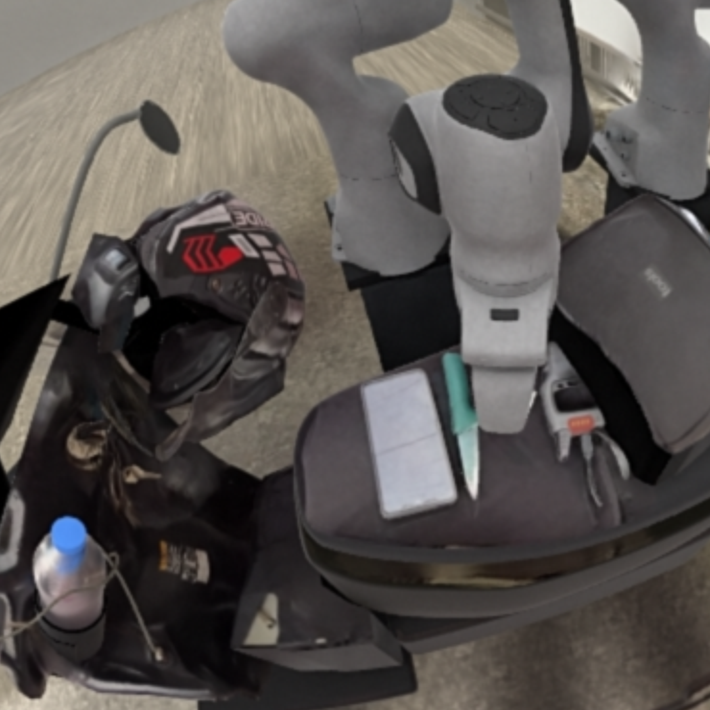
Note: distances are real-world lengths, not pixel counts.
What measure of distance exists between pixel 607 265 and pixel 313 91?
341mm

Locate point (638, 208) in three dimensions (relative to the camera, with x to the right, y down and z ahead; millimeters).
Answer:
(292, -149, 475)

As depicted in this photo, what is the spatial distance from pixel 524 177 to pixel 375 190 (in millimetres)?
321

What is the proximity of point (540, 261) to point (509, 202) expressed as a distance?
0.07 meters

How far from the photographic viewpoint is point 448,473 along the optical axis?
1.657 feet

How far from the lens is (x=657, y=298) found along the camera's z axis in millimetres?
408

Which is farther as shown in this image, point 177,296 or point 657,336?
point 177,296

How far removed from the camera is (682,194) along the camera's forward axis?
2.175 ft

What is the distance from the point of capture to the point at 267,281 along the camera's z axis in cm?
59.2

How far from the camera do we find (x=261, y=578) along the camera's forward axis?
0.69 meters

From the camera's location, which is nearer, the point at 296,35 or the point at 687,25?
the point at 296,35

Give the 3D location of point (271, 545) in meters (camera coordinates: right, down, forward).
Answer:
(-0.117, 0.274, 0.715)

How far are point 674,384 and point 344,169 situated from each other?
0.43m

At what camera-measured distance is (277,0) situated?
419 millimetres

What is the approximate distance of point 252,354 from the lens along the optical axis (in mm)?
585

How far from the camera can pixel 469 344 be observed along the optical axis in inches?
14.82
